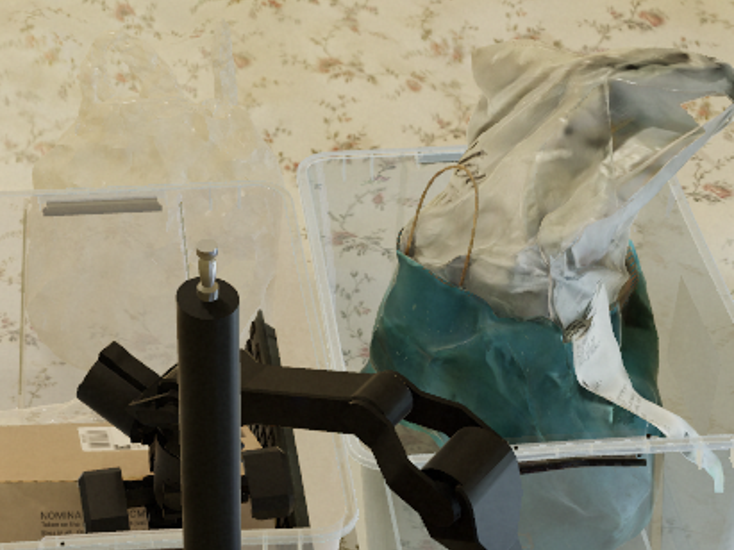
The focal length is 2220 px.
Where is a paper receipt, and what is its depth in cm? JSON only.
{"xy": [593, 352], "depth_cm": 210.9}
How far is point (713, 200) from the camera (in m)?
2.673
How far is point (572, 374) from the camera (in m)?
2.089
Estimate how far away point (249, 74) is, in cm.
295.0
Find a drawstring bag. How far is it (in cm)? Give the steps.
Location: (495, 218)
Edge pixels: (513, 317), (617, 48)
Size in the image = √((617 − 513)² + (317 − 48)²) = 288 px
Actual size ≈ 29.3 cm
Distance = focal length × actual size / size in the image = 2220 × 29.3 / 288 = 225.9 cm
